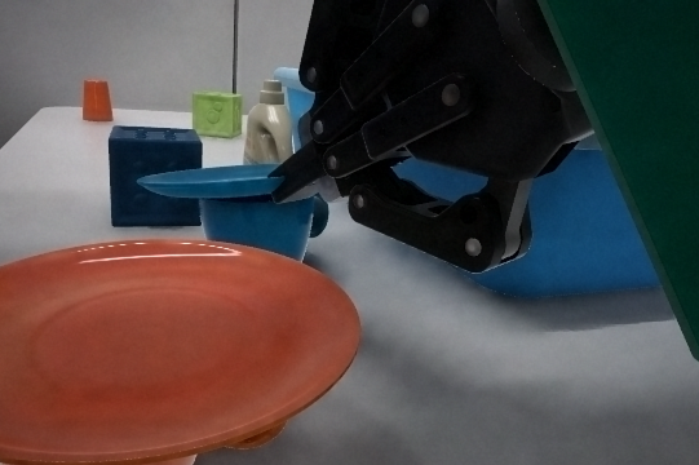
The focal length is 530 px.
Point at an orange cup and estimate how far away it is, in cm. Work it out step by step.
Location: (100, 110)
Opposite edges: (98, 80), (98, 121)
Apparent size = 121 - 80 = 41 px
True size ≈ 5.5 cm
Depth = focal length × true size / apparent size = 530 × 5.5 / 41 = 71.1 cm
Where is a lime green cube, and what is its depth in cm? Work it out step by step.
Location: (207, 115)
Opposite edges: (215, 136), (218, 91)
Apparent size = √((218 - 215)² + (136 - 91)²) = 45 px
True size ≈ 6.1 cm
Depth = focal length × true size / apparent size = 530 × 6.1 / 45 = 71.8 cm
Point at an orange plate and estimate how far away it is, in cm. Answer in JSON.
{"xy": [54, 323], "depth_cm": 12.5}
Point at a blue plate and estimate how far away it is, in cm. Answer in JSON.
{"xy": [228, 185], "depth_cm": 21.5}
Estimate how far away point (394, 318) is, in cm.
24.4
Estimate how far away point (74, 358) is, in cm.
11.2
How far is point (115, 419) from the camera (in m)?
0.10
